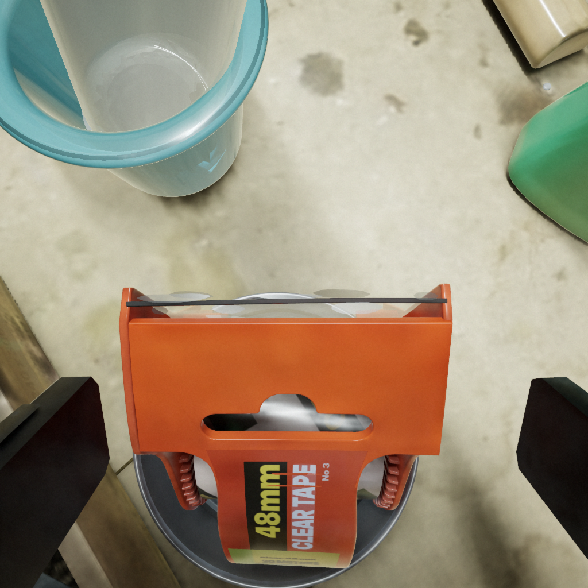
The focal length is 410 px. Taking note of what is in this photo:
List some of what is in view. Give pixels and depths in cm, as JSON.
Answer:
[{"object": "orange tape dispenser", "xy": [287, 413], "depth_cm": 10.6}]

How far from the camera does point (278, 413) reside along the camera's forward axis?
10.6cm

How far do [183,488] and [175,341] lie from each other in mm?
59

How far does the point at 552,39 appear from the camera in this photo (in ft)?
0.526

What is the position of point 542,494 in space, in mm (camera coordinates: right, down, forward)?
(46, 37, 76)

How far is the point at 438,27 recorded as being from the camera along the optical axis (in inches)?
7.08

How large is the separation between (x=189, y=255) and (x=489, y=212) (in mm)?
123

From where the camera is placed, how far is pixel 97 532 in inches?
4.67

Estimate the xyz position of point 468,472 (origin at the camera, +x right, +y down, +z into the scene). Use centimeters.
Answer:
(6.5, 6.7, 15.3)

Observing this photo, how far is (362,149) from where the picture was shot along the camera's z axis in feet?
0.562

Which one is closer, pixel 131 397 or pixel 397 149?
pixel 131 397

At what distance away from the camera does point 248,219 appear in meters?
0.167

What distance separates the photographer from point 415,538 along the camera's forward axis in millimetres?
150

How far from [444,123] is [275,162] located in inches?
2.90

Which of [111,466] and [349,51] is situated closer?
[111,466]

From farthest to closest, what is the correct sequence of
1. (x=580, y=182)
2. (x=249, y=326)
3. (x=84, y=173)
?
1. (x=84, y=173)
2. (x=580, y=182)
3. (x=249, y=326)

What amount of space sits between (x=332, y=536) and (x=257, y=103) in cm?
16.0

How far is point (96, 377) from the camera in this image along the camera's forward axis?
15.7 cm
